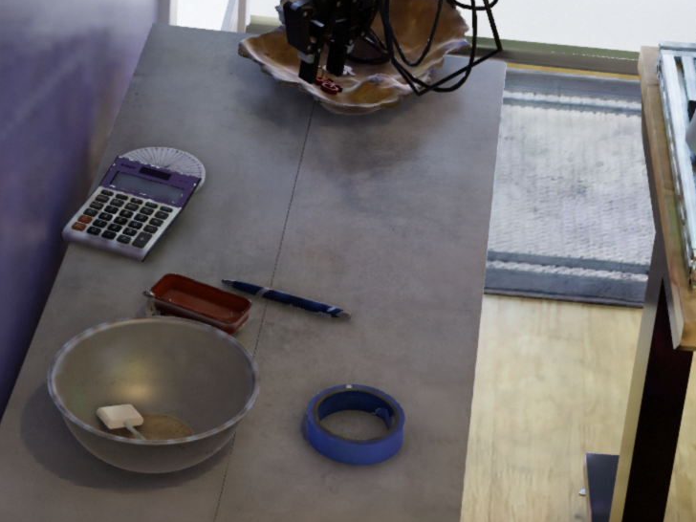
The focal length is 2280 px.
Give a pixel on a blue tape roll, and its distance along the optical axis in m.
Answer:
(337, 446), 2.150 m

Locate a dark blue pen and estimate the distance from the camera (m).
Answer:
[328, 311], 2.348 m

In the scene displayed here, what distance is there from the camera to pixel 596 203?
3983mm

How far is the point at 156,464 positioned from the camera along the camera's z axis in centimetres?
207.4

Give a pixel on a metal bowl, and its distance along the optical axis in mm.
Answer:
[189,402], 2202 mm

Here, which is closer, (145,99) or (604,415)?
(145,99)

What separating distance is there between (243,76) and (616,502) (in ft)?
2.360

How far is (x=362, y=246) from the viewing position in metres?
2.469

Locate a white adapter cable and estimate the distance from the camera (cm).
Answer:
(113, 415), 216.4 cm

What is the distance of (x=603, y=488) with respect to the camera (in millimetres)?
3163

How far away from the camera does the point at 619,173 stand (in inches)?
160.26

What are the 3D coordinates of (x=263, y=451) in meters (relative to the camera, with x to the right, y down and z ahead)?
(-0.080, 0.181, 2.166)

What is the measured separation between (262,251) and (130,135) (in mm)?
275

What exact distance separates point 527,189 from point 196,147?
147.4 centimetres

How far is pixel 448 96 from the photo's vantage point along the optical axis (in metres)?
2.752

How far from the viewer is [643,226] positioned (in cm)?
393.2

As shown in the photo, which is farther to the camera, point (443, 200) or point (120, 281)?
point (443, 200)

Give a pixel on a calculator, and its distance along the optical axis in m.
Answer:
(142, 193), 2.491 m

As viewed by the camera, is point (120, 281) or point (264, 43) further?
point (264, 43)

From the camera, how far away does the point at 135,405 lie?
220.1 cm

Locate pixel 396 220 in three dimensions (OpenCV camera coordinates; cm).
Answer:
(5.3, -4.5, 251.6)

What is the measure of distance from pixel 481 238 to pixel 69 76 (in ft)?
1.578
